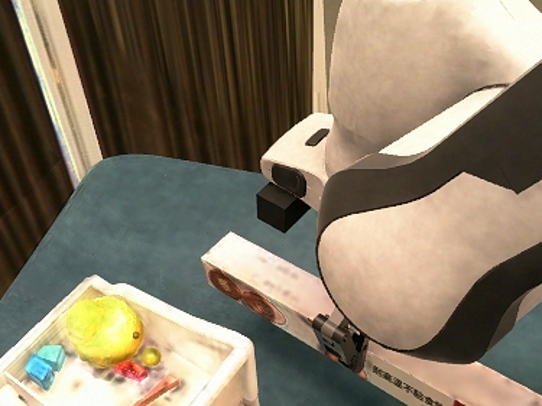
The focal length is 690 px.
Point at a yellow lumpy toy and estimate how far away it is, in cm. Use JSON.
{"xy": [90, 330], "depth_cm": 46.7}
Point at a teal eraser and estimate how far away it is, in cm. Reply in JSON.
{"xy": [54, 359], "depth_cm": 48.6}
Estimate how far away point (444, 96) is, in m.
0.35
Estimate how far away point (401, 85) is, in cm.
35.2
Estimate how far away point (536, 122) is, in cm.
21.2
